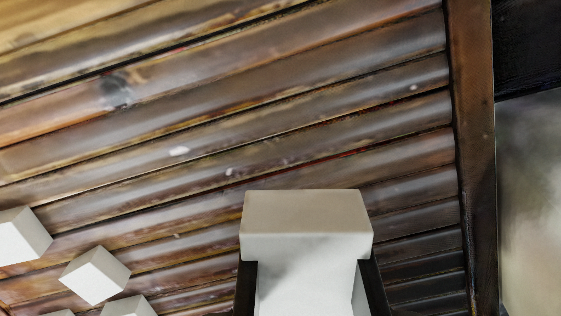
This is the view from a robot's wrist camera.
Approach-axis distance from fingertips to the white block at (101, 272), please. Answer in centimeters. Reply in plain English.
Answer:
Along the gripper's pointing direction, the white block at (101, 272) lies ahead of the fingertips by 15.1 centimeters.
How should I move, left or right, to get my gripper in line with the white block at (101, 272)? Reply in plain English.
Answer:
For alignment with the white block at (101, 272), the direction of travel is left.
